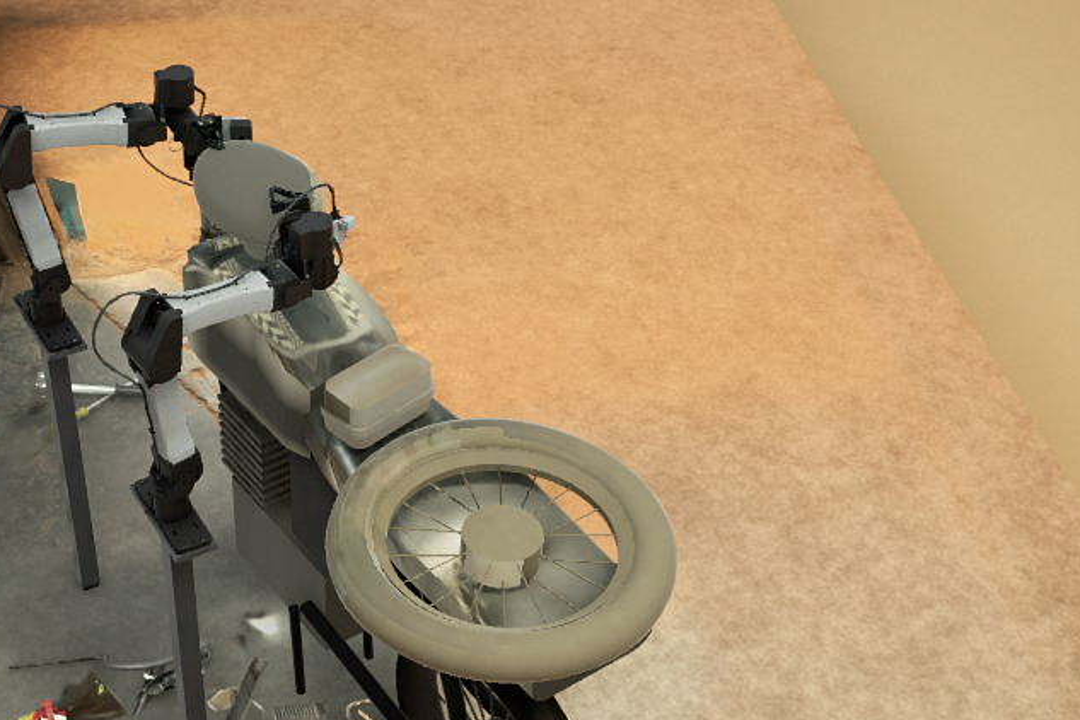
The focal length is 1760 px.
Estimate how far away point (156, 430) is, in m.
2.991
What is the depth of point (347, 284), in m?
3.308
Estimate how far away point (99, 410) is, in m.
4.490
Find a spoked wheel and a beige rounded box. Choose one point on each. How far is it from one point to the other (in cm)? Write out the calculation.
Spoked wheel: at (572, 464), depth ~ 302.1 cm
Beige rounded box: at (384, 391), depth ~ 307.3 cm
Offset across the image ~ 34.9 cm
Depth offset = 307.3 - 302.1 = 5.2 cm
Distance = sqrt(offset across the image**2 + depth offset**2) = sqrt(34.9**2 + 5.2**2) = 35.3 cm
